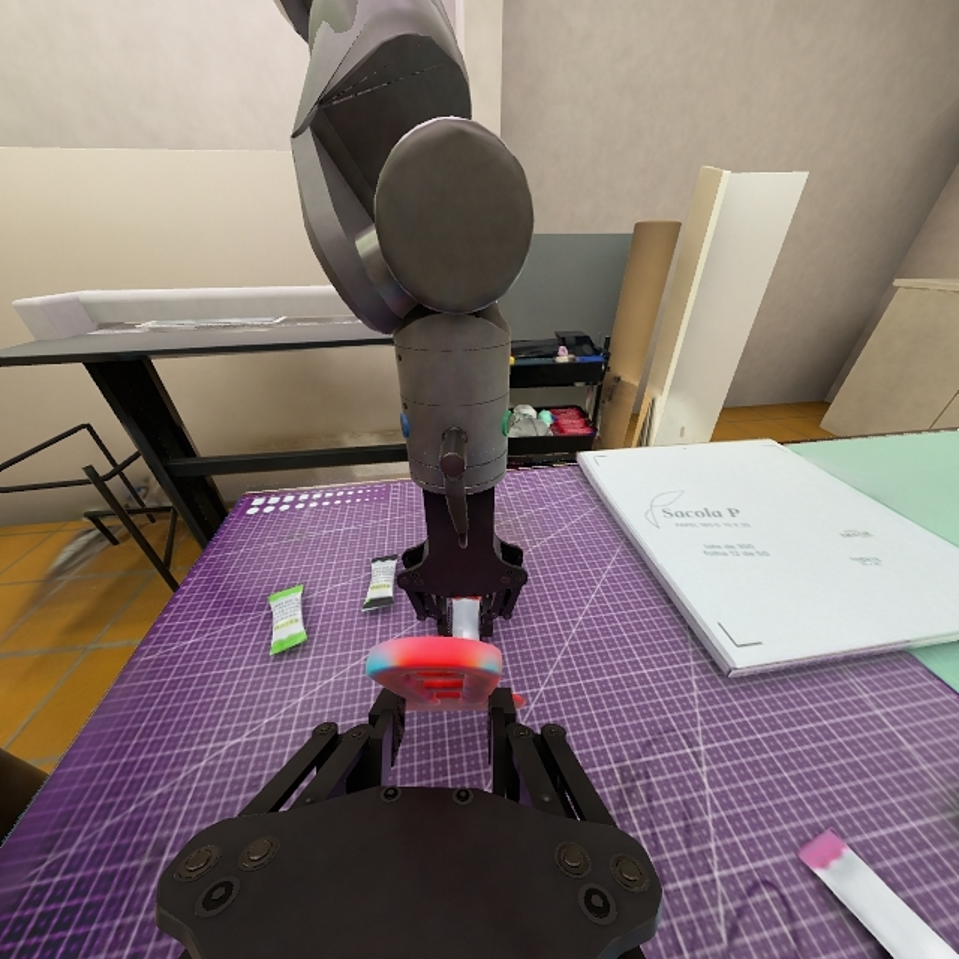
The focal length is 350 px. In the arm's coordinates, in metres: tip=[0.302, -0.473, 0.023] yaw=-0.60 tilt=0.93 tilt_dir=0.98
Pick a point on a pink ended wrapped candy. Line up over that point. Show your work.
Pink ended wrapped candy: pixel (850, 881)
Spot straight below the gripper: (458, 802)
Error right in the image ≈ 0.188 m
Error up in the image ≈ -0.030 m
Image right, in the arm's axes = (cos(yaw), sin(yaw)) = (cos(-0.60), sin(-0.60)) = (0.825, -0.565)
Image up, in the arm's axes = (-sin(yaw), cos(yaw)) = (0.565, 0.825)
Move = error right * image right + error up * image up = 0.188 * (0.825, -0.565) + (-0.030) * (0.565, 0.825) = (0.138, -0.131) m
Goal = tip + move = (0.302, -0.473) + (0.138, -0.131) = (0.440, -0.604) m
Length of the move = sqrt(0.138^2 + (-0.131)^2) = 0.190 m
Lined up to begin with (within 0.02 m)? 0.190 >= 0.02, so no
